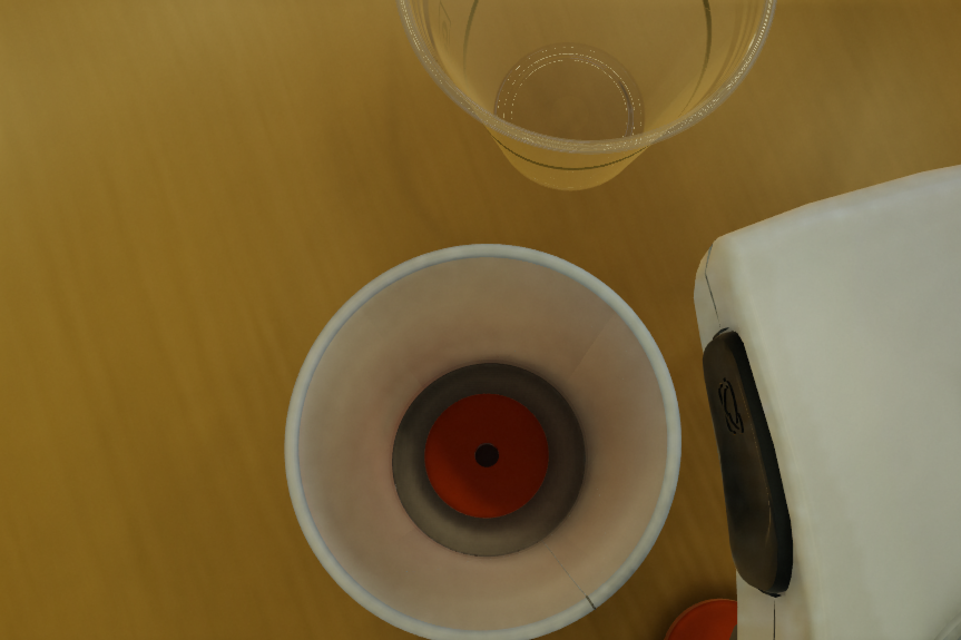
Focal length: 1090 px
Input: The orange disc at pixel (x=520, y=439) less wide than 8 cm? (yes/no)
Output: yes
Input: From this vantage point, how far off is the orange disc at pixel (x=520, y=439)?
Output: 33.2 cm
